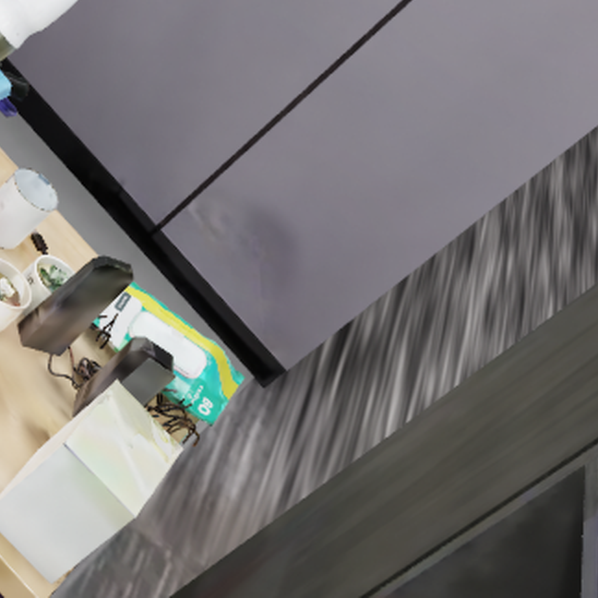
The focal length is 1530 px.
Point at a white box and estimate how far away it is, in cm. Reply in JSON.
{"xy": [104, 440], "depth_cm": 171.7}
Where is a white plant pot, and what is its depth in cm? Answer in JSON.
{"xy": [2, 296], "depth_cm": 194.8}
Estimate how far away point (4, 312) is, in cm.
192.8
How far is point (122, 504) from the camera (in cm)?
167.2
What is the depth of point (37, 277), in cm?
200.1
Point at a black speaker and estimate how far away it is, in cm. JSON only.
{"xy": [45, 331], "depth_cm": 197.4}
